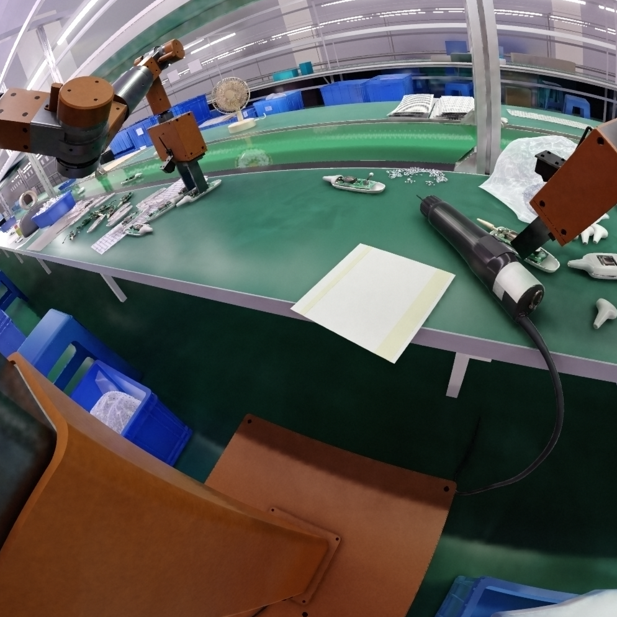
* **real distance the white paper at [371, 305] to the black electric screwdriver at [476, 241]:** 0.124m
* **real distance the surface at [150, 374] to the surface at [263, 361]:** 0.578m
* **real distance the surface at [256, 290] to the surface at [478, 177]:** 0.403m
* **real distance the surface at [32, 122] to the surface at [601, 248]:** 0.670m
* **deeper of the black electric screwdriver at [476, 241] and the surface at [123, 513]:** The black electric screwdriver at [476, 241]
